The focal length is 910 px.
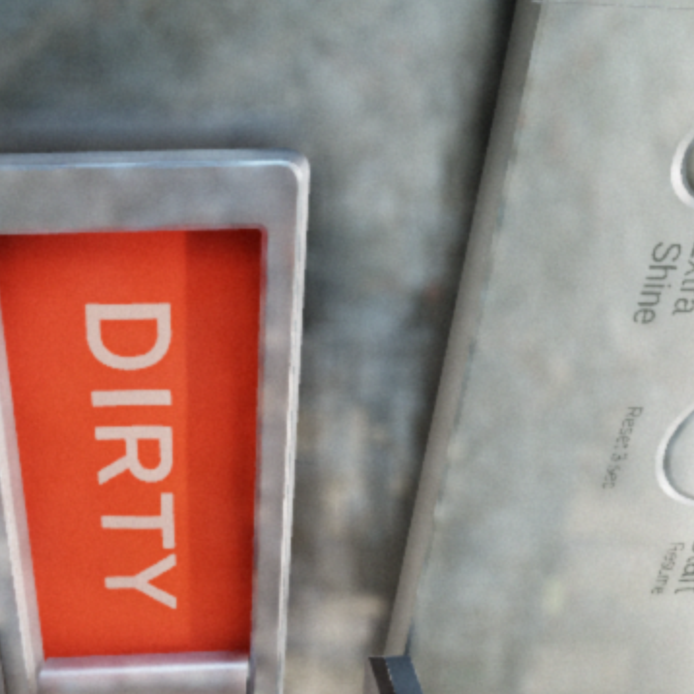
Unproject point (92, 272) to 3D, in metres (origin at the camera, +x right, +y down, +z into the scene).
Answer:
(-0.034, -0.010, 0.120)

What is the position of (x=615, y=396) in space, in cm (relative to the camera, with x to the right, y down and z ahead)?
(3.6, 0.7, 13.3)

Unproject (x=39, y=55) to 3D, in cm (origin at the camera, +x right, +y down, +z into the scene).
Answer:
(-3.9, -3.7, 11.2)

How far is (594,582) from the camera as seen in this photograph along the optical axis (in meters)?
0.150

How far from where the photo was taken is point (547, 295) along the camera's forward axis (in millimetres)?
124

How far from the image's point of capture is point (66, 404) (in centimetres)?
12.8

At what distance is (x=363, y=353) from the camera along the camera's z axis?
0.139 metres

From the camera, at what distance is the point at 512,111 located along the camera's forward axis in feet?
0.375

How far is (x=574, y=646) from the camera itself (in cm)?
15.7

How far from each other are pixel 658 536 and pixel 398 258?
0.197ft

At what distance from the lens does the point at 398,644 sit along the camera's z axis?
15.7 centimetres

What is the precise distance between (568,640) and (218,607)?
2.29 inches

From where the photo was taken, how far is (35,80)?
114 millimetres

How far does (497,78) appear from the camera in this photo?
0.122 metres
